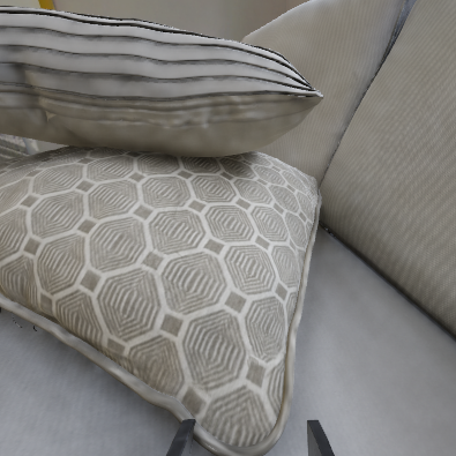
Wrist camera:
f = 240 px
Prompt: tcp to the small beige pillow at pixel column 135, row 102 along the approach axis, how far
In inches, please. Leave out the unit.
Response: 0.8

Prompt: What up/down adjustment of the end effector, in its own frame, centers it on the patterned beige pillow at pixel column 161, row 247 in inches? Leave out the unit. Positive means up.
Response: 4.5

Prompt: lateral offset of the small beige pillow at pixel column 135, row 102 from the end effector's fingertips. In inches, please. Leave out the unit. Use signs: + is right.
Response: -3.9

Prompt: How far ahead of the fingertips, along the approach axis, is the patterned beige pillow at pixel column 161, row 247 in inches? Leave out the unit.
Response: 0.5

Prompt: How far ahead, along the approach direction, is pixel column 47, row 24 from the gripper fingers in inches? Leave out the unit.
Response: 0.4

